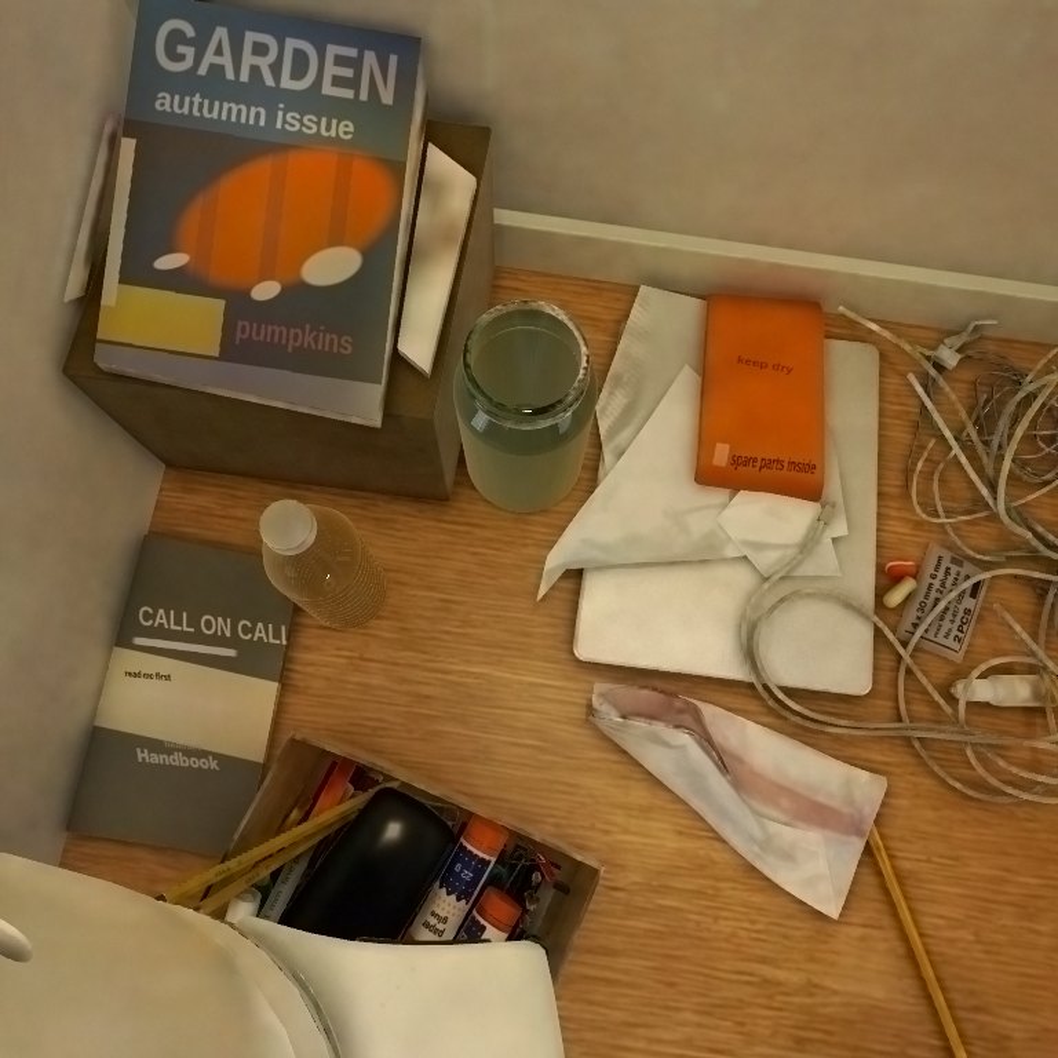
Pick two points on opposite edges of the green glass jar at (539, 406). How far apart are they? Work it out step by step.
Actual size ≈ 8.8 cm
Edge pixels: (454, 406), (596, 406)
Apparent size = 596 − 454 = 142 px
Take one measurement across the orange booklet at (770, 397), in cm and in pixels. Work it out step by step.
Actual size ≈ 9.6 cm
Edge pixels: (700, 392), (825, 401)
Apparent size = √((825 − 700)² + (401 − 392)²) = 125 px
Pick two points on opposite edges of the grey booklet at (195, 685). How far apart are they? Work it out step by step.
Actual size ≈ 20.7 cm
Edge pixels: (153, 844), (231, 551)
Apparent size = √((231 − 153)² + (844 − 551)²) = 303 px
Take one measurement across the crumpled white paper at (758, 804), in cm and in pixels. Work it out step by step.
Actual size ≈ 17.8 cm
Edge pixels: (621, 747), (863, 849)
Apparent size = √((863 − 621)² + (849 − 747)²) = 263 px
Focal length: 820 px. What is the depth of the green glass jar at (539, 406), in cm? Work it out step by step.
Depth = focal length × actual size ÷ apparent size = 820 × 8.8 ÷ 142 = 50.8 cm
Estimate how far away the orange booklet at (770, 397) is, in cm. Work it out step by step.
Depth = focal length × actual size ÷ apparent size = 820 × 9.6 ÷ 125 = 63.0 cm
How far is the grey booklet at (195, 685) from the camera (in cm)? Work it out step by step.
Depth = focal length × actual size ÷ apparent size = 820 × 20.7 ÷ 303 = 56.0 cm
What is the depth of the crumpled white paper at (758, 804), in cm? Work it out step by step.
Depth = focal length × actual size ÷ apparent size = 820 × 17.8 ÷ 263 = 55.5 cm
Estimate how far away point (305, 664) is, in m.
0.598
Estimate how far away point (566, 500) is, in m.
0.637
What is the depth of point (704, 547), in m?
0.604
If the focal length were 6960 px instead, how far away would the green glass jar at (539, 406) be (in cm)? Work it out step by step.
Depth = focal length × actual size ÷ apparent size = 6960 × 8.8 ÷ 142 = 431.3 cm
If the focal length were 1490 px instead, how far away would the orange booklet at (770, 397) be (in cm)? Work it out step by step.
Depth = focal length × actual size ÷ apparent size = 1490 × 9.6 ÷ 125 = 114.4 cm
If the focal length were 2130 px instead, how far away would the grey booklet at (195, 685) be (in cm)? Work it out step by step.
Depth = focal length × actual size ÷ apparent size = 2130 × 20.7 ÷ 303 = 145.5 cm
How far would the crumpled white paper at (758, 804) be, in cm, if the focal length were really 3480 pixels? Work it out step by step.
Depth = focal length × actual size ÷ apparent size = 3480 × 17.8 ÷ 263 = 235.5 cm
